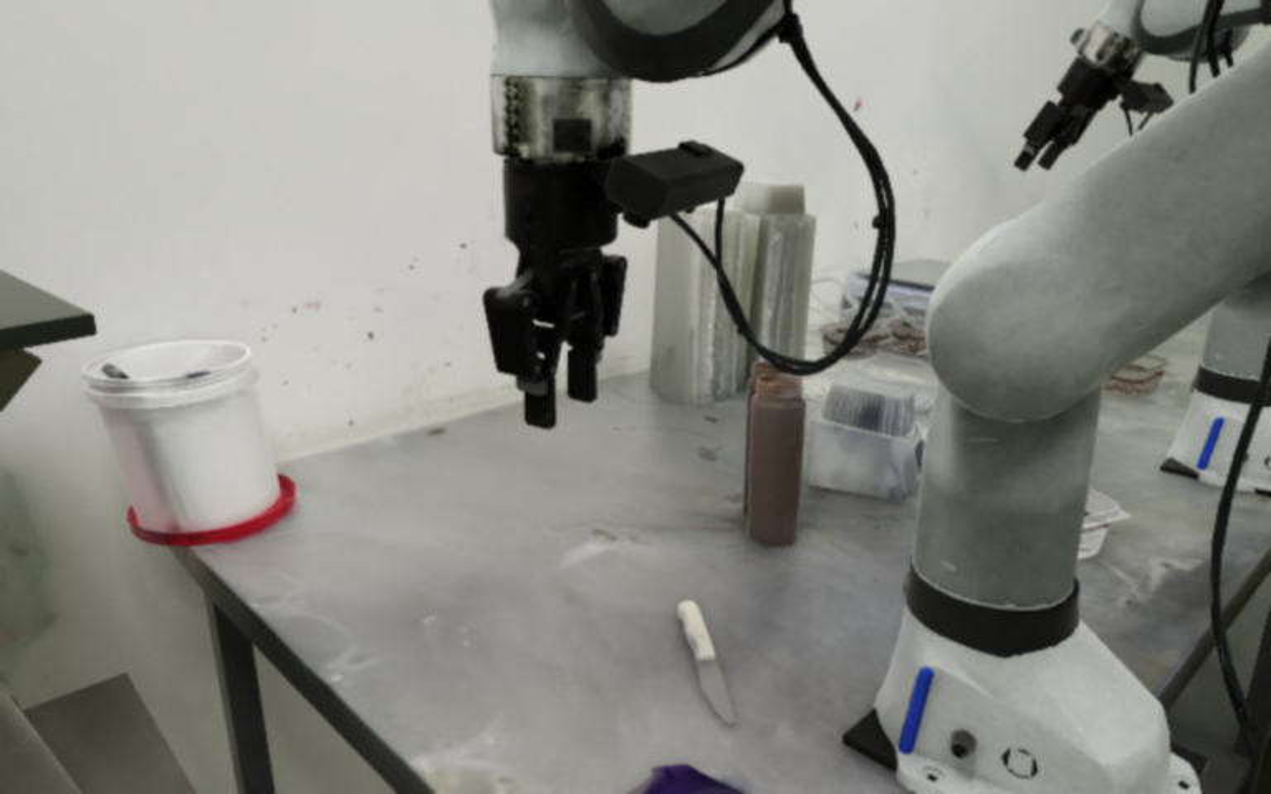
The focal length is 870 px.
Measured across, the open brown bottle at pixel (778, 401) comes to 57mm.
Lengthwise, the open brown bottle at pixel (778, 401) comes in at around 193mm.
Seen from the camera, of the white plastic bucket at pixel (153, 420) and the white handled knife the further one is the white plastic bucket.
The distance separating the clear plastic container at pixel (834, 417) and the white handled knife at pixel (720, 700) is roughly 499mm.
